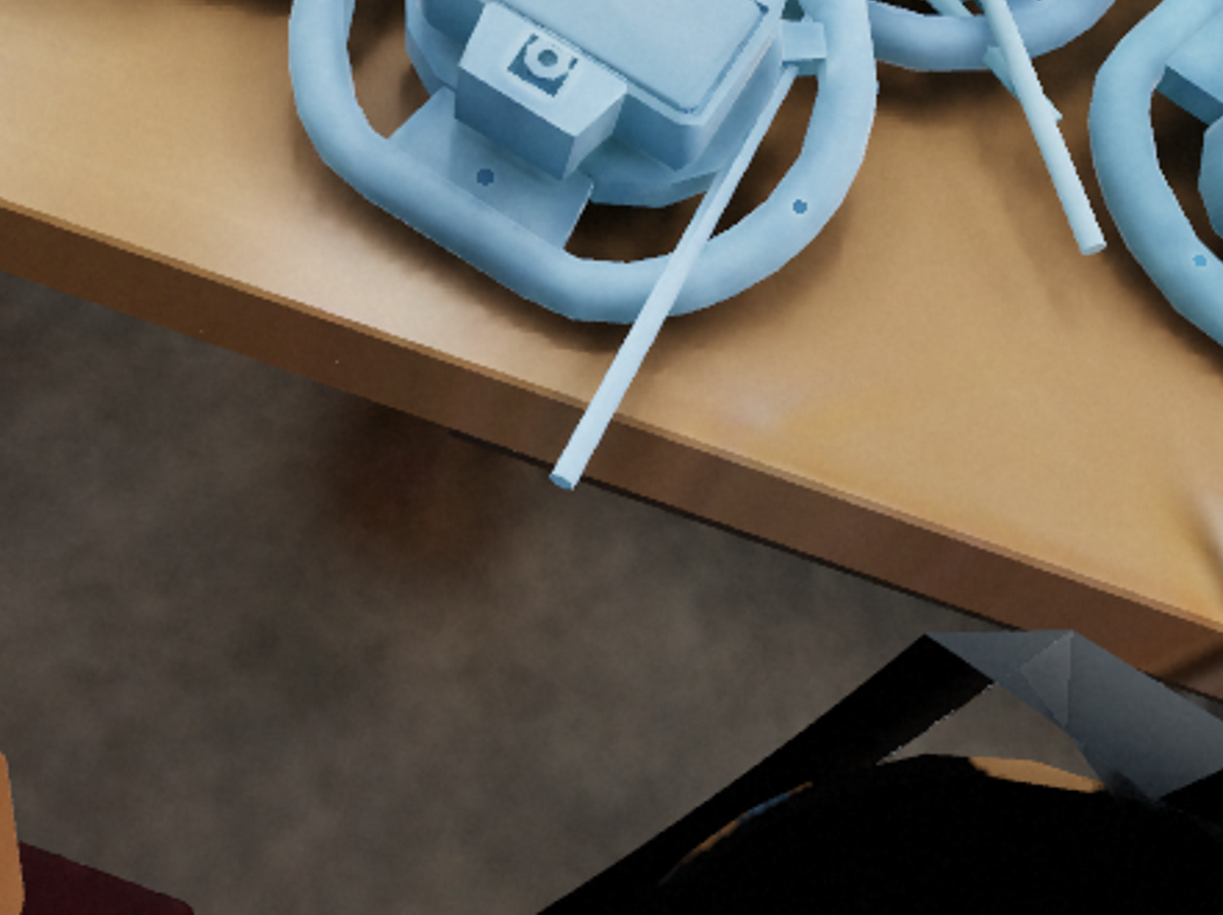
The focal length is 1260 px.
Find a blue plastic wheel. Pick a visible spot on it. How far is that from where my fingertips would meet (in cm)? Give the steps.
Where the fingertips would meet: pixel (564, 825), depth ≈ 8.3 cm
Blue plastic wheel: pixel (522, 201), depth ≈ 21.3 cm
Ahead = object depth - fingertip depth = 21.3 - 8.3 = 13.0 cm
Right of the fingertips ≈ 0.4 cm
Down from the fingertips ≈ -6.3 cm
Straight-line distance = √(ahead² + right² + down²) = √(13.0² + 0.4² + (-6.3)²) = 14.5 cm
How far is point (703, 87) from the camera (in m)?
0.203
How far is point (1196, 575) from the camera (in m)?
0.207
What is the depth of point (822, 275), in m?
0.228
